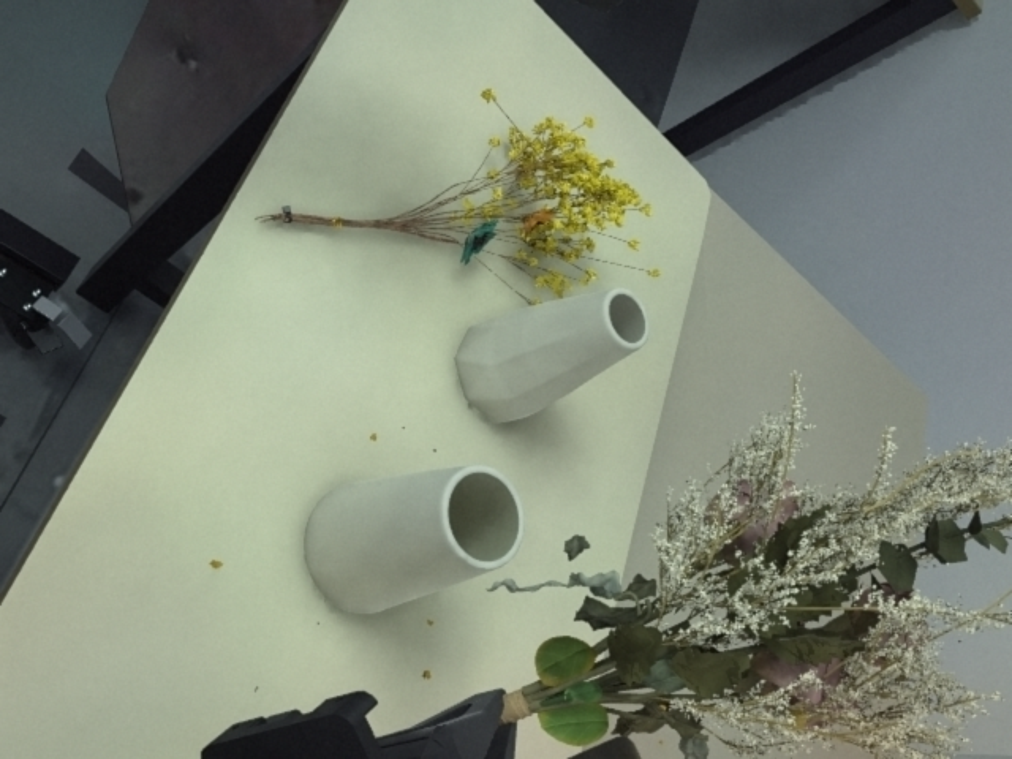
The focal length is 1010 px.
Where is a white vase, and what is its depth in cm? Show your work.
Pixel: (483, 524)
Edges: (394, 476), (433, 592)
Size in the image = √((433 − 394)² + (592 − 476)²) = 122 px
Real size ≈ 6.9 cm
Depth = focal length × real size / size in the image = 1010 × 6.9 / 122 = 57.1 cm
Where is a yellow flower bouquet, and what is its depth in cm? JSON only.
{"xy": [472, 245], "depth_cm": 70.7}
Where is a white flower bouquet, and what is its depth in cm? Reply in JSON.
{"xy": [778, 674], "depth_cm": 36.1}
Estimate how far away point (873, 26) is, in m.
1.690
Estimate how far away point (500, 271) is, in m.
0.769
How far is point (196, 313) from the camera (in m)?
0.602
